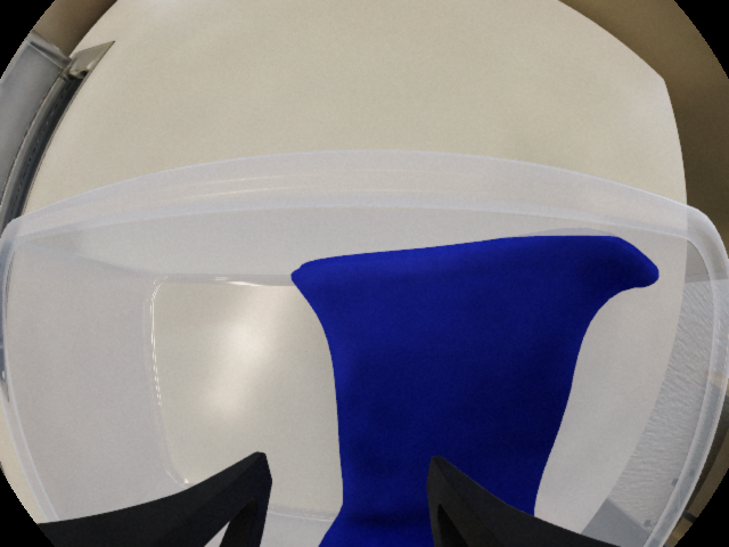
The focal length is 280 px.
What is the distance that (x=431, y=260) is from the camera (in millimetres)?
52

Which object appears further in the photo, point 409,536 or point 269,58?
point 269,58

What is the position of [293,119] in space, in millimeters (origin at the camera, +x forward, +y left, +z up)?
(136, 39, 84)

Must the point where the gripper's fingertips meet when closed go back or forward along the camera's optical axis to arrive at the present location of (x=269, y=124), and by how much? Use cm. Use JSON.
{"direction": "forward", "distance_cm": 6.6}

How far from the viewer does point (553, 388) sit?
85 millimetres

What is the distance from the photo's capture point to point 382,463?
0.089 metres

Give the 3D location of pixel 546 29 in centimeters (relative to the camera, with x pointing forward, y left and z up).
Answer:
(14.0, -15.3, 20.5)

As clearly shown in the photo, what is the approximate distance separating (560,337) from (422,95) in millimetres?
138

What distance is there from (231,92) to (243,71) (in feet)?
0.064

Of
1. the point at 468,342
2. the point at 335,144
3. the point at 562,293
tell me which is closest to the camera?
the point at 562,293

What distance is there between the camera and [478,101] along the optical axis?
0.440 feet

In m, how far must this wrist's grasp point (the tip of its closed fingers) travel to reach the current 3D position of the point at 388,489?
0.041

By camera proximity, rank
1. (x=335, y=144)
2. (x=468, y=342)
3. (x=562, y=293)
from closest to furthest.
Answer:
1. (x=562, y=293)
2. (x=468, y=342)
3. (x=335, y=144)

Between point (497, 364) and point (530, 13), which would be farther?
point (530, 13)

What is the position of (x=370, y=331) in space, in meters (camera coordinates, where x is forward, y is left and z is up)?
(0.079, -0.002, -0.016)

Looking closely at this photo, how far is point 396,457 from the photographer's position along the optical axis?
0.089m

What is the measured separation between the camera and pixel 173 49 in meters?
0.149

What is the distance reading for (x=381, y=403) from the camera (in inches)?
3.57

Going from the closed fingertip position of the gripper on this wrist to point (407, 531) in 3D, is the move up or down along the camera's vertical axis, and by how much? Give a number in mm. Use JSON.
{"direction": "down", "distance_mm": 52}

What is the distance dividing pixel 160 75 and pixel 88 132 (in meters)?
0.091

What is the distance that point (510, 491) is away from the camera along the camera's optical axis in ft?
0.300

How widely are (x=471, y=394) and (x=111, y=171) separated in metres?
0.257

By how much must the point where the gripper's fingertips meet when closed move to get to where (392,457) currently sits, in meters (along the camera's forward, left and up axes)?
(0.018, -0.015, -0.008)

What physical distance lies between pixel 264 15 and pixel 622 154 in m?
0.285

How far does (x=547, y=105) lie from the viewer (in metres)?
0.133

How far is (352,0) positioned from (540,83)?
15.0 centimetres

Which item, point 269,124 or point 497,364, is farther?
point 269,124
